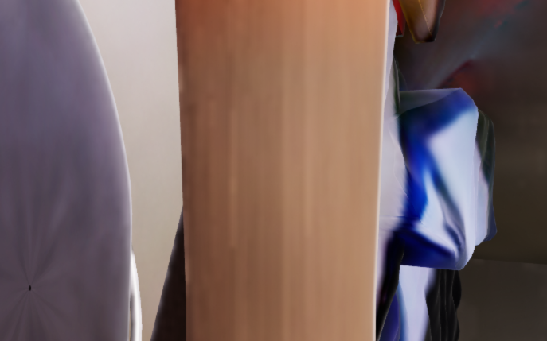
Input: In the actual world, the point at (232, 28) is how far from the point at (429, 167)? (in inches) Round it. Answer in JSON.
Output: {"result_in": 23}
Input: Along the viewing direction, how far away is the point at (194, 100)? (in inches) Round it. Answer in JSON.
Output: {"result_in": 3}
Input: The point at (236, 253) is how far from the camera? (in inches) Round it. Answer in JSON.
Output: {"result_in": 3}
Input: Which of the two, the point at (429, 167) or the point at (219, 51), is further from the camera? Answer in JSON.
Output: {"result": "point at (429, 167)"}
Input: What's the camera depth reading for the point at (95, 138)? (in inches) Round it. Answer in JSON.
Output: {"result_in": 6}
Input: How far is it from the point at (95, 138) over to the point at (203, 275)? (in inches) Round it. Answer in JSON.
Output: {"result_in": 3}
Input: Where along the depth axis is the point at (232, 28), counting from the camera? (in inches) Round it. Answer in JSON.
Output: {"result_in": 3}
